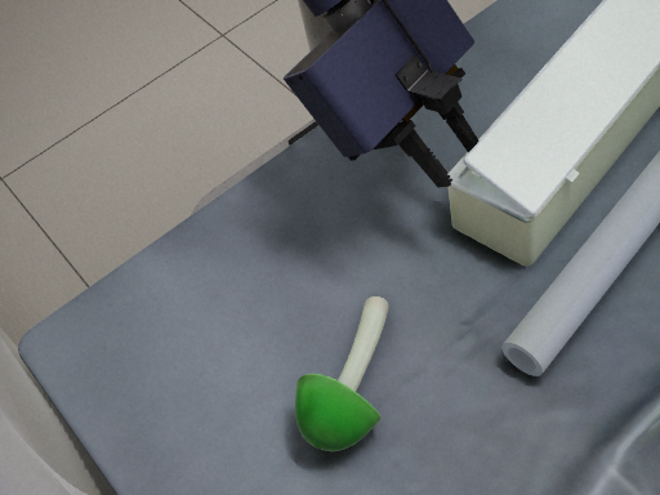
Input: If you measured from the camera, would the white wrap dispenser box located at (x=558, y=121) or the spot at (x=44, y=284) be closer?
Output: The white wrap dispenser box located at (x=558, y=121)
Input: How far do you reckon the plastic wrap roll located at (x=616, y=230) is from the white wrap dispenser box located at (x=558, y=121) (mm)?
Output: 106 mm
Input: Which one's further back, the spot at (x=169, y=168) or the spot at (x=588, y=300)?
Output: The spot at (x=169, y=168)
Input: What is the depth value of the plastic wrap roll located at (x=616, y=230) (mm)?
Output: 838 mm
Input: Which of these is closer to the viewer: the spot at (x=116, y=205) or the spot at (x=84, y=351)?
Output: The spot at (x=84, y=351)
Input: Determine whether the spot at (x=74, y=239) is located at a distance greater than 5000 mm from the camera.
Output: No
